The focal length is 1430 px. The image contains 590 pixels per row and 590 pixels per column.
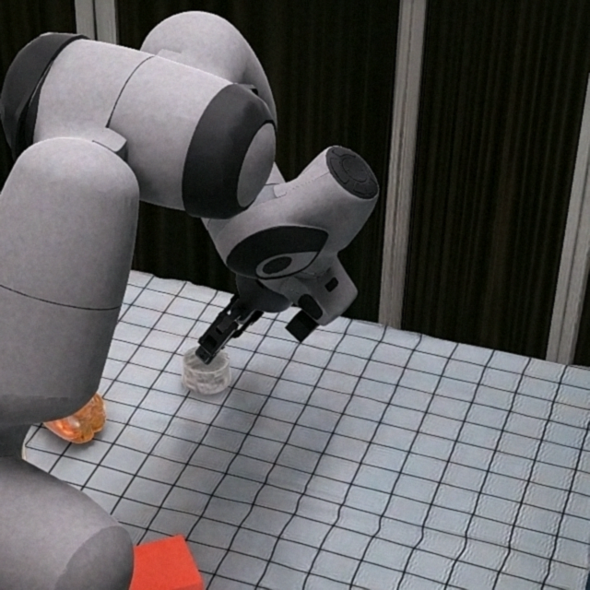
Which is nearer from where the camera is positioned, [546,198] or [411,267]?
[546,198]

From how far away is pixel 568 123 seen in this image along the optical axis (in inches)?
75.77

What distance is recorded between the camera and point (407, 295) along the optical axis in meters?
2.565

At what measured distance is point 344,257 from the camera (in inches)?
99.26

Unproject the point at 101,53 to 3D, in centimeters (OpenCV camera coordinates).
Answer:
(-14.6, -18.3, 108.2)

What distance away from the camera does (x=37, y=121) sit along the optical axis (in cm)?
106.5

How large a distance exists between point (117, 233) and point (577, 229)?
3.510 feet

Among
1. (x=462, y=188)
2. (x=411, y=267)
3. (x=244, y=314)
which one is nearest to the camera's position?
(x=244, y=314)

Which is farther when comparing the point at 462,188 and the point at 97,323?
the point at 462,188

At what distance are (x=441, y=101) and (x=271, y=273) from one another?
2.901 feet

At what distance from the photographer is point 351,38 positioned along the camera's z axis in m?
2.275

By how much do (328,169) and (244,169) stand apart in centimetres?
41.7

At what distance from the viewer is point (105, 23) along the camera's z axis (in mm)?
2074

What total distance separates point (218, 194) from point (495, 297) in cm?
124.4

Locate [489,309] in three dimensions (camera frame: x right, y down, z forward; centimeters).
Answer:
(30.8, 2.3, 226.0)

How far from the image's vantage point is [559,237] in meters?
2.011

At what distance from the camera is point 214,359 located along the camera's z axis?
1.765 metres
